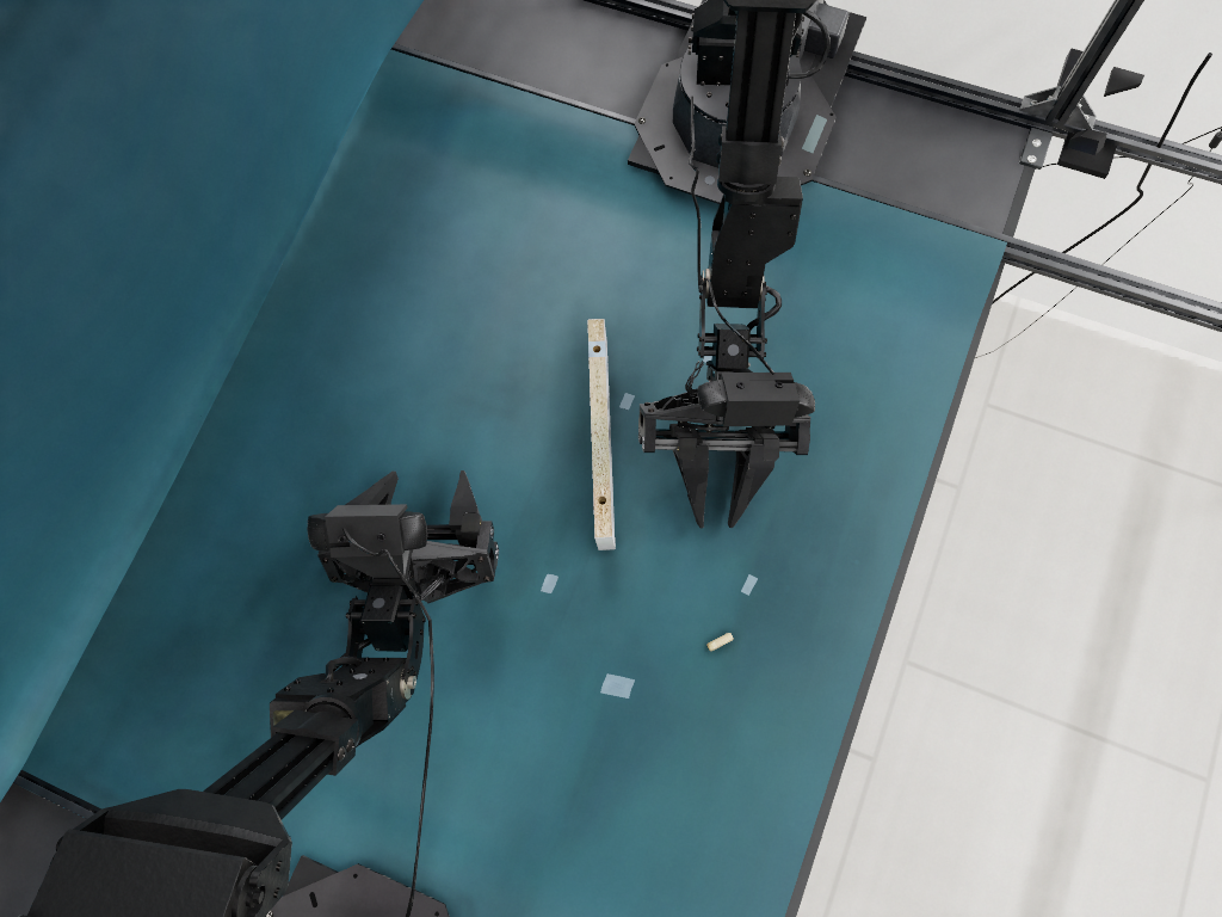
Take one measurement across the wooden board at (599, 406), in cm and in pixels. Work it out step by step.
Actual span ≈ 22.8 cm
Edges: (596, 318), (605, 550)
Span in the image = √((605 − 596)² + (550 − 318)²) = 232 px
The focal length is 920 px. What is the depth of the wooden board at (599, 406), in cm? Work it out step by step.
Depth = focal length × actual span ÷ span in the image = 920 × 22.8 ÷ 232 = 90.4 cm
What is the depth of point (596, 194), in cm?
101.3
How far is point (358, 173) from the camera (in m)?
1.041
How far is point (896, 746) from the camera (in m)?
1.518
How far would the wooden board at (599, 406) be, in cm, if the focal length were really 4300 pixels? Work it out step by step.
Depth = focal length × actual span ÷ span in the image = 4300 × 22.8 ÷ 232 = 422.6 cm
